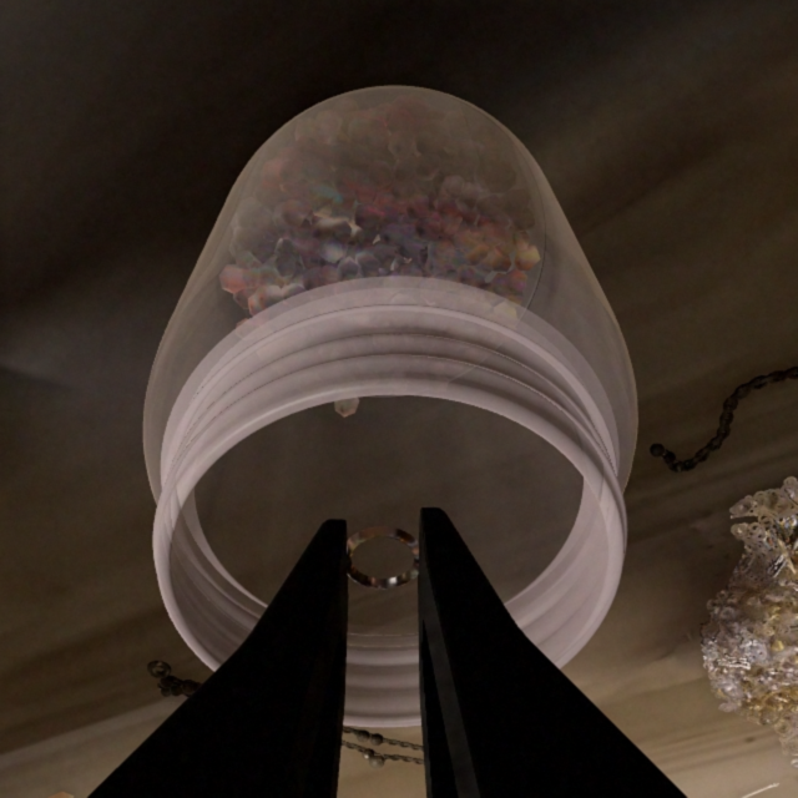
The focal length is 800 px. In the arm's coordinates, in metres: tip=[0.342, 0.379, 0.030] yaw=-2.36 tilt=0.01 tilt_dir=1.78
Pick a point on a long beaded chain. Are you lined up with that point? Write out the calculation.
Long beaded chain: pixel (193, 686)
Spot straight below the gripper: (387, 286)
Error right in the image ≈ -0.072 m
Error up in the image ≈ -0.178 m
Image right, in the arm's axes = (cos(yaw), sin(yaw)) = (cos(-2.36), sin(-2.36)) = (-0.710, -0.704)
Image up, in the arm's axes = (-sin(yaw), cos(yaw)) = (0.704, -0.710)
Move = error right * image right + error up * image up = -0.072 * (-0.710, -0.704) + (-0.178) * (0.704, -0.710) = (-0.074, 0.177) m
New position = tip + move = (0.342, 0.379) + (-0.074, 0.177) = (0.268, 0.556) m
Length of the move = sqrt((-0.074)^2 + 0.177^2) = 0.192 m
Lined up (within 0.02 m)? 0.192 >= 0.02, so no
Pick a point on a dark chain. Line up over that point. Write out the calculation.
Dark chain: pixel (793, 370)
Spot straight below the gripper: (387, 286)
Error right in the image ≈ 0.112 m
Error up in the image ≈ -0.035 m
Image right, in the arm's axes = (cos(yaw), sin(yaw)) = (cos(-2.36), sin(-2.36)) = (-0.710, -0.704)
Image up, in the arm's axes = (-sin(yaw), cos(yaw)) = (0.704, -0.710)
Move = error right * image right + error up * image up = 0.112 * (-0.710, -0.704) + (-0.035) * (0.704, -0.710) = (-0.104, -0.054) m
New position = tip + move = (0.342, 0.379) + (-0.104, -0.054) = (0.238, 0.325) m
Length of the move = sqrt((-0.104)^2 + (-0.054)^2) = 0.117 m
Lined up before the move (within 0.02 m)? 0.117 >= 0.02, so no
